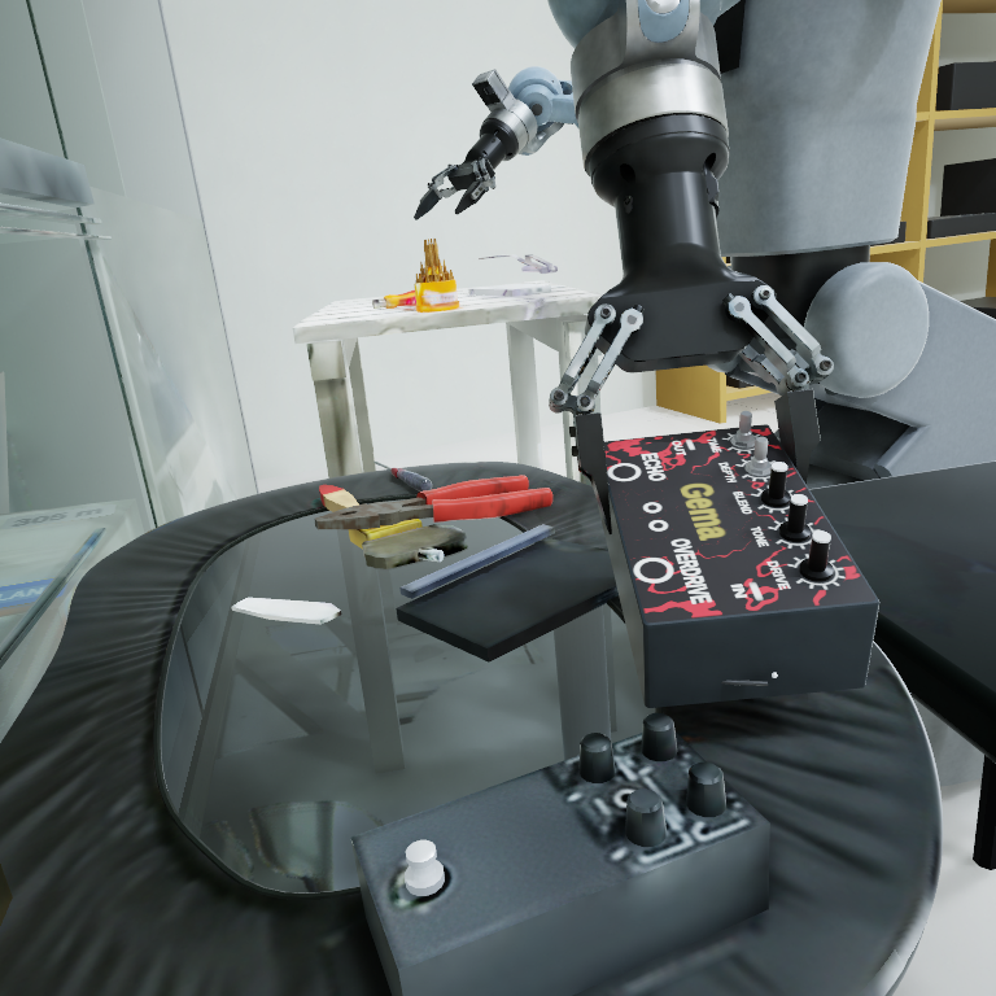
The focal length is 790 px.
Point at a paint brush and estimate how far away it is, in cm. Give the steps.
Location: (379, 550)
Edge pixels: (363, 550), (465, 533)
Span in pixels = sqrt((465 - 363)**2 + (550 - 533)**2) = 103 px
Physical span ~ 7.7 cm
Distance = focal length * physical span / span in pixels = 790 * 7.7 / 103 = 59.1 cm
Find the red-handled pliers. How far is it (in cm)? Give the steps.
Location: (472, 505)
Edge pixels: (315, 517), (551, 491)
Span in pixels = sqrt((551 - 315)**2 + (517 - 491)**2) = 237 px
Physical span ~ 19.2 cm
Distance = focal length * physical span / span in pixels = 790 * 19.2 / 237 = 64.0 cm
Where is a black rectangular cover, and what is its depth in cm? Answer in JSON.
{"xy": [512, 592], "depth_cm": 49.0}
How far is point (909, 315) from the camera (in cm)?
83.7
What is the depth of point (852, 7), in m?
0.737
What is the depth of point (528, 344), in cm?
136.4
